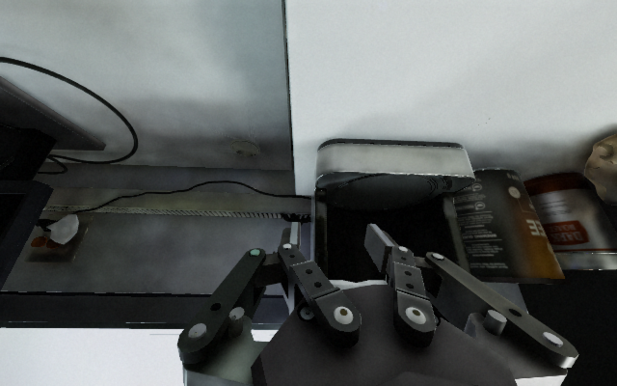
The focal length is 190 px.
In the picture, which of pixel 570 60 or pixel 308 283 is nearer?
pixel 308 283

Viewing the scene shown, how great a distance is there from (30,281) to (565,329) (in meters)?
1.163

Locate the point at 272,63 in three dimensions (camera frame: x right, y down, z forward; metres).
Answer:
(-0.054, -0.194, 0.285)

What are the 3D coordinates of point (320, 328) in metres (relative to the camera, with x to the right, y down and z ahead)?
(0.004, 0.049, 0.069)

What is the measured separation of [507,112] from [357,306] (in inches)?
9.97

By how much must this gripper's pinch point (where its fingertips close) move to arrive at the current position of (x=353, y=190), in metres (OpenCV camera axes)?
(0.044, -0.037, 0.108)

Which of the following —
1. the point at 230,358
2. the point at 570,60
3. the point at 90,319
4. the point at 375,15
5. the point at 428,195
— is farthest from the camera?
the point at 90,319

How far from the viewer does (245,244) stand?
0.526 meters

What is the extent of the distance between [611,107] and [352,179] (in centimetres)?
25.7

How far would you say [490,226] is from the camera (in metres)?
0.270

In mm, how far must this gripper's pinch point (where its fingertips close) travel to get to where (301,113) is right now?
126

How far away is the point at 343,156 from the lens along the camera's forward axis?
0.226 metres

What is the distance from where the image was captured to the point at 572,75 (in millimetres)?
158

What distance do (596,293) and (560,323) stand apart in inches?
3.46

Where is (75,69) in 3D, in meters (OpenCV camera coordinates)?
(-0.369, -0.195, 0.301)

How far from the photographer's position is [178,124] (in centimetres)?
41.0

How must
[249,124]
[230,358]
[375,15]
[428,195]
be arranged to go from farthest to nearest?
1. [249,124]
2. [428,195]
3. [375,15]
4. [230,358]

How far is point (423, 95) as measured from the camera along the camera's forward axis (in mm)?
178

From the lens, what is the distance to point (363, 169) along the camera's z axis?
22.0 cm

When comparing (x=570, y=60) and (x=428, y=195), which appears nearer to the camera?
(x=570, y=60)

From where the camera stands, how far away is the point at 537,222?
0.269 m

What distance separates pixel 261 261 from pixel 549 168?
1.473ft

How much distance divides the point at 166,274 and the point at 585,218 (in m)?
0.816

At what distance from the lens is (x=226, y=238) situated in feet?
1.737

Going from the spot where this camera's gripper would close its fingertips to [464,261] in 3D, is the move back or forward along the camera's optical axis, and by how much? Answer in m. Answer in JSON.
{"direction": "forward", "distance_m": 0.074}

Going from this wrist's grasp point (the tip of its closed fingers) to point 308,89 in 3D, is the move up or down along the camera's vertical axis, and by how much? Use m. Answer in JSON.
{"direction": "up", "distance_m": 0.129}
